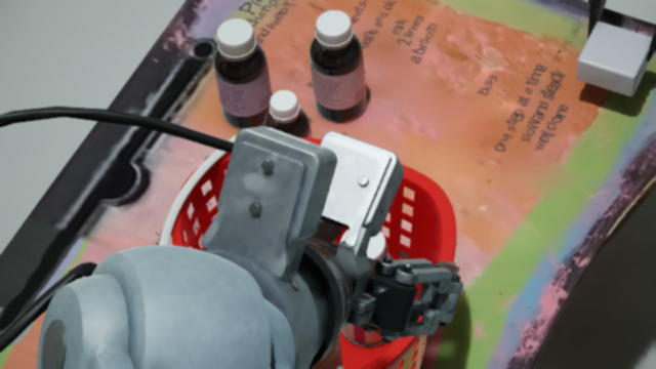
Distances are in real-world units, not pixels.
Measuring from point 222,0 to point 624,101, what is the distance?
0.36 m

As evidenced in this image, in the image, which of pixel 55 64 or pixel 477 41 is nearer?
pixel 477 41

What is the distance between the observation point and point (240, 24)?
1190mm

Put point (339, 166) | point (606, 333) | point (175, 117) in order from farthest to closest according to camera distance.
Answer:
point (606, 333), point (175, 117), point (339, 166)

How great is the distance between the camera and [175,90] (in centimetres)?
128.3

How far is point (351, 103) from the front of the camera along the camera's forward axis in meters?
1.23

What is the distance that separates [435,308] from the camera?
2.782ft

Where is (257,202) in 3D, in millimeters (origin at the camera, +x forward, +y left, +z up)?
(675, 31, -8)

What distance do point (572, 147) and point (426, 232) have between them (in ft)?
0.66

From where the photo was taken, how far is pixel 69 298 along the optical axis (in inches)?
24.03

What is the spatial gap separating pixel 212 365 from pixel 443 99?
0.69 meters

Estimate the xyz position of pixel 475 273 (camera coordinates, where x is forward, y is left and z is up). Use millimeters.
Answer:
(1159, -111, -67)

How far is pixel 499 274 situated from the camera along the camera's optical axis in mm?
1157

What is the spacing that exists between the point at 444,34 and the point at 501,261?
9.16 inches

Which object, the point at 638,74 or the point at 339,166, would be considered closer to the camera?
the point at 339,166

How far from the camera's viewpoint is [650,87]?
125.3cm

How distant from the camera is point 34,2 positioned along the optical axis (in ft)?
5.71

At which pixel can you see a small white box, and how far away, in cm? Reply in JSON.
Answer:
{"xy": [609, 64], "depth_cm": 119.9}
